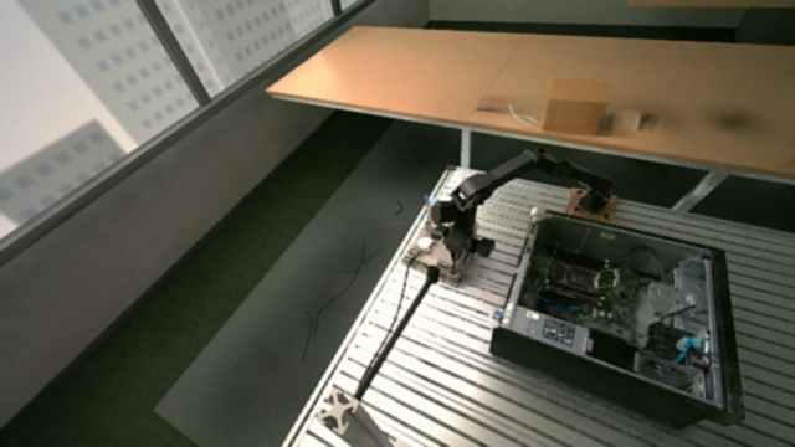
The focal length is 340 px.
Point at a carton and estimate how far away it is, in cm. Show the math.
Pixel: (581, 109)
Edges: (573, 132), (578, 80)
Size in the image = √((578 − 573)² + (132 − 80)²) = 52 px
Actual size ≈ 24.3 cm
Distance from the camera = focal length × actual size ÷ size in the image = 340 × 24.3 ÷ 52 = 158.9 cm
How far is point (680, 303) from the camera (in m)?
0.843
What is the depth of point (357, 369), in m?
0.946
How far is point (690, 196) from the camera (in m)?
1.556
